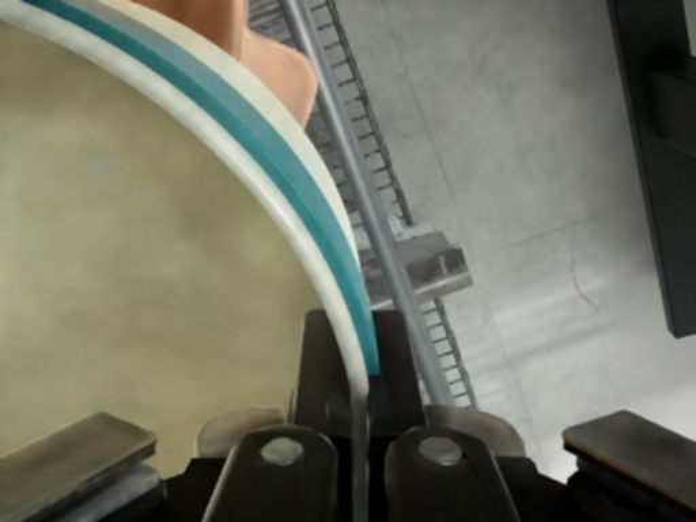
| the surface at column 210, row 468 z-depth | 8.8 centimetres. |
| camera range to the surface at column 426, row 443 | 8.2 centimetres. |
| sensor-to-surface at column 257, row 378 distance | 16.2 centimetres. |
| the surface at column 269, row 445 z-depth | 8.2 centimetres. |
